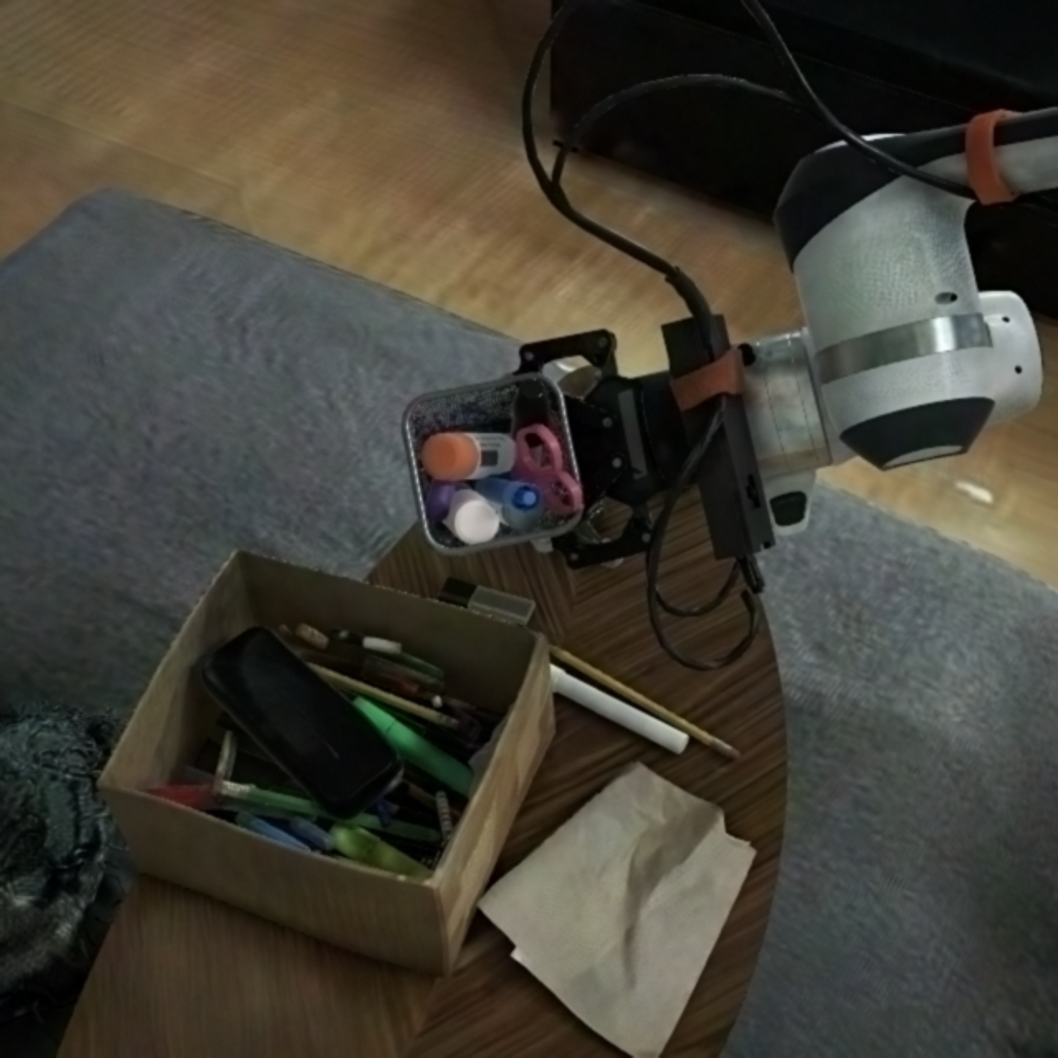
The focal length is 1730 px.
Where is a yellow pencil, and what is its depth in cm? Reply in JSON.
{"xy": [432, 713], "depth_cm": 114.3}
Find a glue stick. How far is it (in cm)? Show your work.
Location: (480, 526)
Edge pixels: (456, 535), (484, 497)
Span in the image = sqrt((484 - 456)**2 + (535 - 497)**2) = 47 px
Real span ~ 2.8 cm
Depth = focal length * real span / span in the image = 1730 * 2.8 / 47 = 103.1 cm
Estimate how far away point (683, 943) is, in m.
1.08
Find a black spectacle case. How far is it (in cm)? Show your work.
Location: (328, 749)
Edge pixels: (268, 755), (335, 687)
Span in the image = sqrt((335 - 268)**2 + (755 - 687)**2) = 95 px
Real span ~ 6.1 cm
Depth = focal length * real span / span in the image = 1730 * 6.1 / 95 = 111.1 cm
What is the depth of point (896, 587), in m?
1.87
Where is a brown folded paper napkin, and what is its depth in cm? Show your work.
Location: (632, 910)
Edge pixels: (555, 993), (722, 809)
Span in the image = sqrt((722 - 555)**2 + (993 - 809)**2) = 248 px
Real span ~ 16.3 cm
Depth = focal length * real span / span in the image = 1730 * 16.3 / 248 = 113.7 cm
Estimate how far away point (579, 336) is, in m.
1.08
